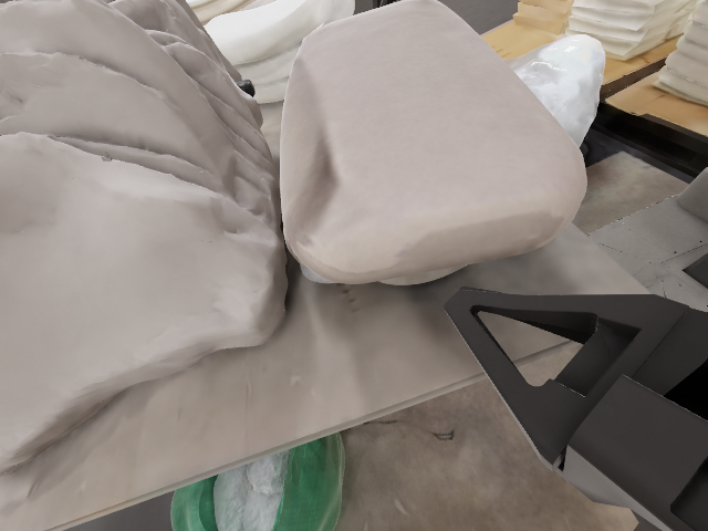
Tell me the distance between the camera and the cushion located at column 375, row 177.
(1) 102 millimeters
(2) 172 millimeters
(2) 172 millimeters
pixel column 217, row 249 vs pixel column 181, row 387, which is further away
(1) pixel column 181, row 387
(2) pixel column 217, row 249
(1) pixel column 181, row 387
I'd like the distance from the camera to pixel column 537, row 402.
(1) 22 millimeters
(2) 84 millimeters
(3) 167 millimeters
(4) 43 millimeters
(2) 84 millimeters
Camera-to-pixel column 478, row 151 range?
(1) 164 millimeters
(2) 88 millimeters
(1) 164 millimeters
